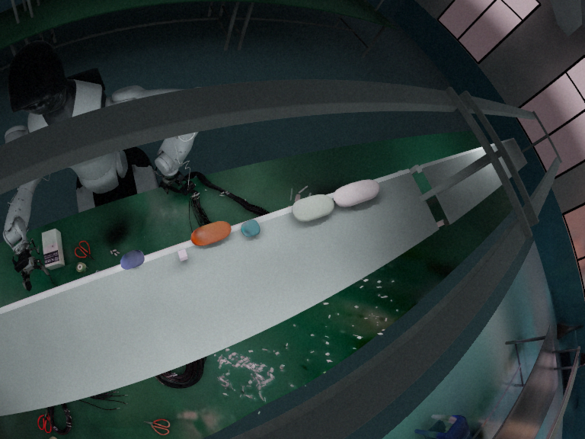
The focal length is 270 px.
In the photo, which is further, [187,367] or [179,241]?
[179,241]

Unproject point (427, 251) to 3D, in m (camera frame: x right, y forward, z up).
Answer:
(0.942, 1.681, -0.225)

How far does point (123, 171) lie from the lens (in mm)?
1152

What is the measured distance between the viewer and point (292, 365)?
112.6 centimetres

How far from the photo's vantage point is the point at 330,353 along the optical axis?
3.969 ft

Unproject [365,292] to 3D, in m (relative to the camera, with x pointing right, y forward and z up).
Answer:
(0.403, 1.399, -0.403)

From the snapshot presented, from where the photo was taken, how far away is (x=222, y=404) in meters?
0.954

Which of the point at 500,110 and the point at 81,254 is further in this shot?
the point at 500,110

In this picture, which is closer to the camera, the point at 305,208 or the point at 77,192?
the point at 305,208

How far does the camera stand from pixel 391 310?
141.7cm

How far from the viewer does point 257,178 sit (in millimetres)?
1416

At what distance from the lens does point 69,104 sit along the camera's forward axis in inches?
22.75

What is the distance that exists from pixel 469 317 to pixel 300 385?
36.29 inches

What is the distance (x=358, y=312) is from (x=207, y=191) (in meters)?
1.013

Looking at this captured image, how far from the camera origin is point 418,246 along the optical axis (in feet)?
5.462

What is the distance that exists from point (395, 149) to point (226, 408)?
6.677 feet

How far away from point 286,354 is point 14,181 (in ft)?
3.936

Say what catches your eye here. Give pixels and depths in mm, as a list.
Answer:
- white box [50,241]: 857 mm
- orange ellipsoid [208,235]: 732 mm
